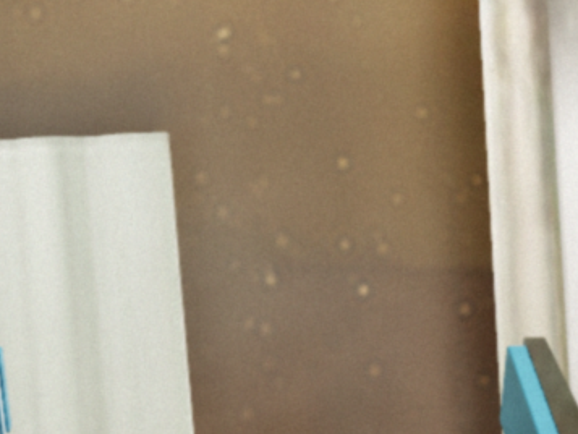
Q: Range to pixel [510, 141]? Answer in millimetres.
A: Roughly 345 mm.
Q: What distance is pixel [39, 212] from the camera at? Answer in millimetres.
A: 303 mm from the camera.
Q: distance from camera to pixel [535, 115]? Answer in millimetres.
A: About 340 mm.
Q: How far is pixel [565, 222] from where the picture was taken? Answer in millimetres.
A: 335 mm, roughly.
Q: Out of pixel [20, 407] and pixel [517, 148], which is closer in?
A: Pixel [20, 407] is nearer.
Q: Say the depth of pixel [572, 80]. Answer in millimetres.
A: The depth is 345 mm.
